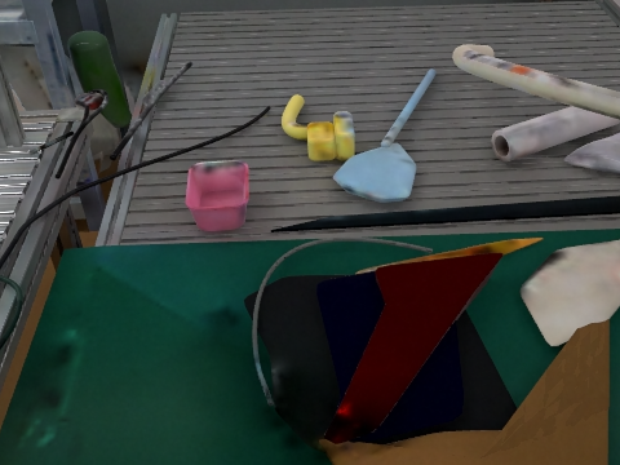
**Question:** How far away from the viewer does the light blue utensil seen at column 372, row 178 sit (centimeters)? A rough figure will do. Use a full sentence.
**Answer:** The range from the camera to the light blue utensil seen at column 372, row 178 is 96 cm.

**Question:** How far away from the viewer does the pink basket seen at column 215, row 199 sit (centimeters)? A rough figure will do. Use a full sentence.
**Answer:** The range from the camera to the pink basket seen at column 215, row 199 is 97 cm.

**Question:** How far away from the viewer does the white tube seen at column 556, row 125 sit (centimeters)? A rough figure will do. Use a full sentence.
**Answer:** The range from the camera to the white tube seen at column 556, row 125 is 102 cm.

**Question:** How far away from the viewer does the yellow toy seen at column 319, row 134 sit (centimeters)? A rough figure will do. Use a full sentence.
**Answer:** The range from the camera to the yellow toy seen at column 319, row 134 is 103 cm.

